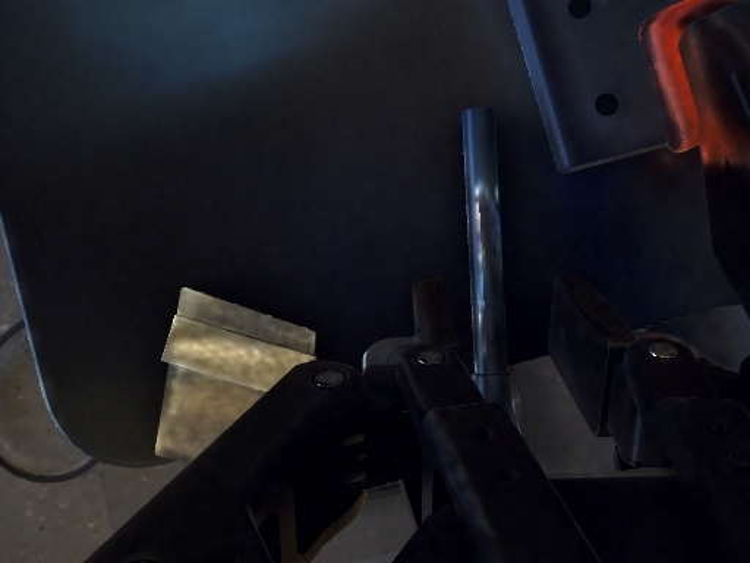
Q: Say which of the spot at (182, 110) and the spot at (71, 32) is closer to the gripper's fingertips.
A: spot at (182, 110)
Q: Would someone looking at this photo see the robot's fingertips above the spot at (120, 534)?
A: yes
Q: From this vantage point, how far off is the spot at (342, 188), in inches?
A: 7.4
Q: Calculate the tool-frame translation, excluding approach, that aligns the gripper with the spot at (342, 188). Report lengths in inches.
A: left: 1.5, then up: 0.9
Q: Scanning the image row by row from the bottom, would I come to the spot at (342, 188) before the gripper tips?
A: no
